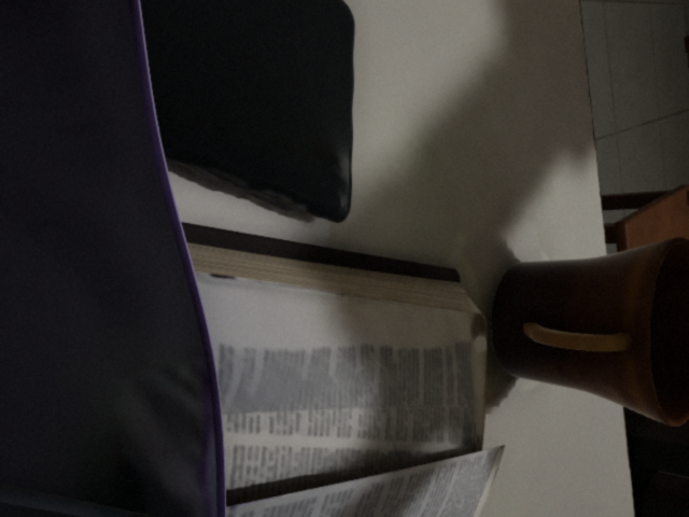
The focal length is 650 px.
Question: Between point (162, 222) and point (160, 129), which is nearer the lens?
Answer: point (162, 222)

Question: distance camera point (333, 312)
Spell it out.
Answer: two hundred thirty-three millimetres

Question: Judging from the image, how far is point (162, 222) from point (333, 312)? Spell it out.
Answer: ninety-nine millimetres

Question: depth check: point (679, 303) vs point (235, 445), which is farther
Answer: point (679, 303)

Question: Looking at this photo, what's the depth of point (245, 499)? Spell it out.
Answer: one hundred ninety-nine millimetres

